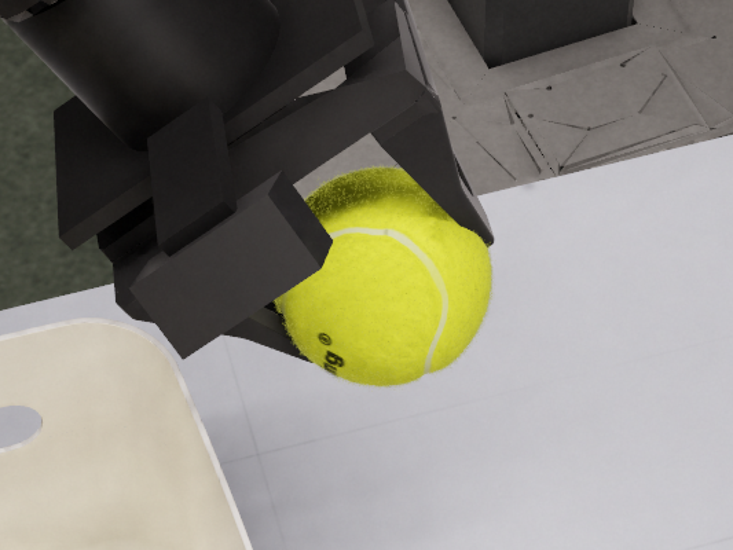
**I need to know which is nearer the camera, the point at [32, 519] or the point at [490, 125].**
the point at [32, 519]

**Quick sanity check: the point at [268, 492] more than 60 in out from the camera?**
no

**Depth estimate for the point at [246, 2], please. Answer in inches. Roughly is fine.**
22 in

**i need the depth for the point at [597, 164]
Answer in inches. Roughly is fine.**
57 in

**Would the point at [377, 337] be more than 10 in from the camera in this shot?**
yes

